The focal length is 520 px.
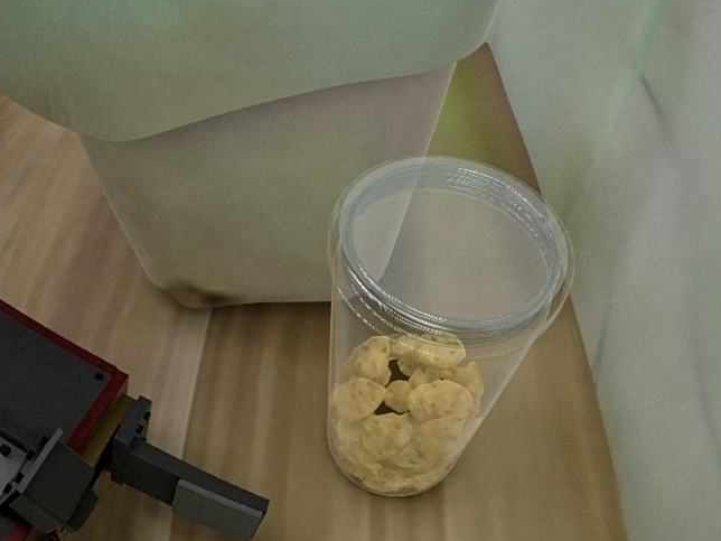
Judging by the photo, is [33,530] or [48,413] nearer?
[33,530]

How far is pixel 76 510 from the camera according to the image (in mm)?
137

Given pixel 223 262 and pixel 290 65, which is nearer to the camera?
pixel 290 65

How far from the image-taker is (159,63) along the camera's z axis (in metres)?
0.16

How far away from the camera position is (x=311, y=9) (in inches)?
6.06

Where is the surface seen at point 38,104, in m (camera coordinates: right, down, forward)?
(-0.123, -0.059, 0.165)

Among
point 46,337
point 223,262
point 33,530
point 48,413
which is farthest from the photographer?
point 223,262

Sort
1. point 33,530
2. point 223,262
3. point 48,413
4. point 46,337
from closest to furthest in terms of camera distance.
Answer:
point 33,530 → point 48,413 → point 46,337 → point 223,262

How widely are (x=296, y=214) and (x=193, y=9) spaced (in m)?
0.12

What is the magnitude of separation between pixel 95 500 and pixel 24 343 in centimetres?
9.0

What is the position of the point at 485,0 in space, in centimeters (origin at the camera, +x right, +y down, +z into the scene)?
(4.6, -10.1, 17.3)

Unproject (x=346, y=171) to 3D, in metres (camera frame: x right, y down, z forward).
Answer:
(-0.007, -0.045, 0.235)

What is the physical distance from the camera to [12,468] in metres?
0.15

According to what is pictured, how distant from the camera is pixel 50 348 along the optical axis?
20.1 cm

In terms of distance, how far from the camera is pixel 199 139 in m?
0.21

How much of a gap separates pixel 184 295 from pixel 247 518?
0.15 m

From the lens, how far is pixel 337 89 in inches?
7.82

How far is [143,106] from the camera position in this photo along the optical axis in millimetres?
176

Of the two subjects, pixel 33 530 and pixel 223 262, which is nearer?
pixel 33 530

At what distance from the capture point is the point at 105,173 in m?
0.23

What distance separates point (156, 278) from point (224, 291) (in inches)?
1.72

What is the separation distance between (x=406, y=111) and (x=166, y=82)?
0.10 m
